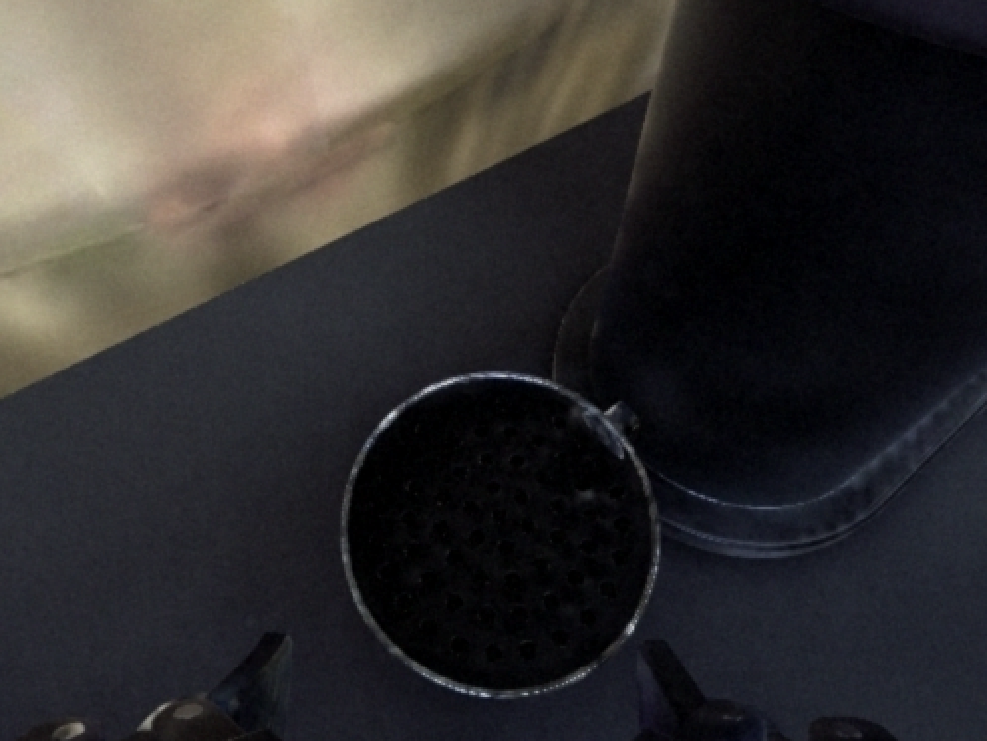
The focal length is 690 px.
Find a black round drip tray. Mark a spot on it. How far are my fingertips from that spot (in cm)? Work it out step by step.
Where the fingertips would meet: pixel (465, 659), depth ≈ 18.2 cm
Black round drip tray: pixel (563, 541), depth ≈ 19.8 cm
Forward = object depth - fingertip depth = 19.8 - 18.2 = 1.6 cm
Right of the fingertips ≈ 2.8 cm
Down from the fingertips ≈ -2.5 cm
Distance = sqrt(forward^2 + right^2 + down^2) = sqrt(1.6^2 + 2.8^2 + (-2.5)^2) = 4.1 cm
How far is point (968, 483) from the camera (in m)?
0.242
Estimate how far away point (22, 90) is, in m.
0.303
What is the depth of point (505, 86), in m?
0.552
